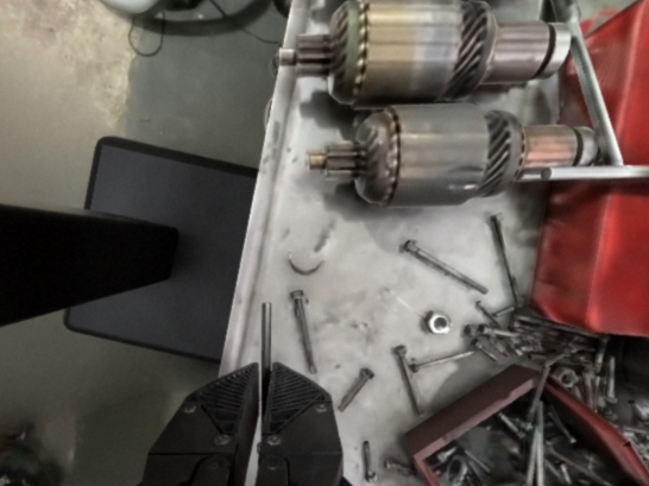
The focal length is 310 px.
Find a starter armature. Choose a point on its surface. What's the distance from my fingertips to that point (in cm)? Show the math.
Where the fingertips would meet: pixel (265, 389), depth ≈ 16.0 cm
Starter armature: pixel (390, 38), depth ≈ 15.9 cm
Forward = object depth - fingertip depth = 15.9 - 16.0 = -0.1 cm
Right of the fingertips ≈ 6.4 cm
Down from the fingertips ≈ -17.9 cm
Total distance = sqrt(forward^2 + right^2 + down^2) = sqrt((-0.1)^2 + 6.4^2 + (-17.9)^2) = 19.0 cm
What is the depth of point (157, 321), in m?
0.873
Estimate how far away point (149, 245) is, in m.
0.696
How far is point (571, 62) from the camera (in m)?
0.212
